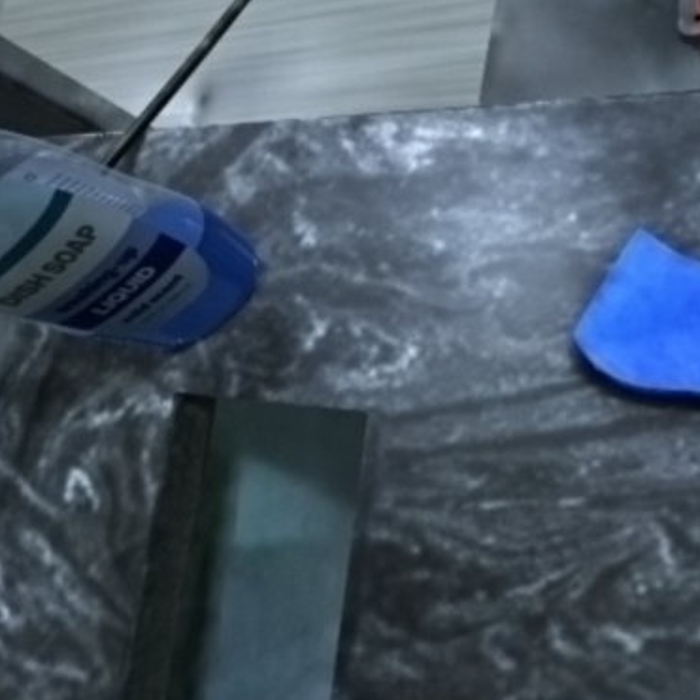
Depth-wise, the surface at x=527, y=14 or the surface at x=665, y=295: which comes first? Format: JSON
Answer:
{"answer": "surface at x=665, y=295"}
Answer this for the image: the surface at x=329, y=282 closer to the camera than the surface at x=578, y=123? Format: JSON
Answer:
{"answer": false}
Please compare the surface at x=463, y=266 and the surface at x=608, y=404 and say which is nearer to the camera. Format: JSON
Answer:
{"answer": "surface at x=608, y=404"}
does the camera sit more than 270 mm from the surface at x=250, y=466
Format: JSON
Answer:
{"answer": true}
How much distance lies between the surface at x=250, y=466 and the surface at x=578, y=123, point to point (mm)? Format: JSON
Answer:
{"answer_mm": 389}
Find the real distance, not the image one, between the surface at x=665, y=295 and the surface at x=329, y=282. (in mm) Format: JSON
Answer:
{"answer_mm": 193}
Roughly how far is the surface at x=608, y=404 from the surface at x=527, y=14 in the actual scene (mm)? Format: JSON
Answer:
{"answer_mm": 346}
